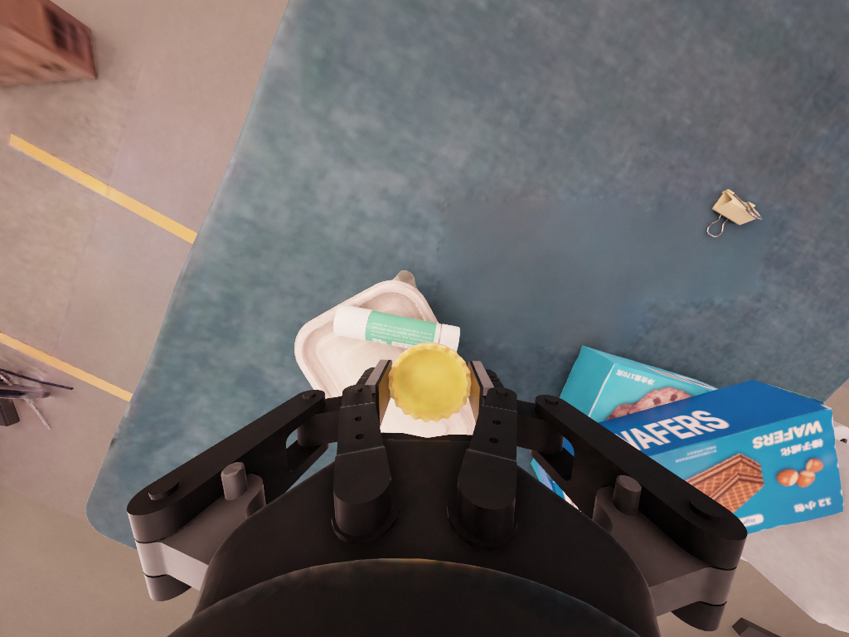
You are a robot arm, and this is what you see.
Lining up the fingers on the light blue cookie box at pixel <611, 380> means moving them 165 millimetres right and 37 millimetres down.
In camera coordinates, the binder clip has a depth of 240 millimetres.
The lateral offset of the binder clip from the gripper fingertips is 280 millimetres right.
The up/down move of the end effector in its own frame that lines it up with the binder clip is 119 millimetres up.
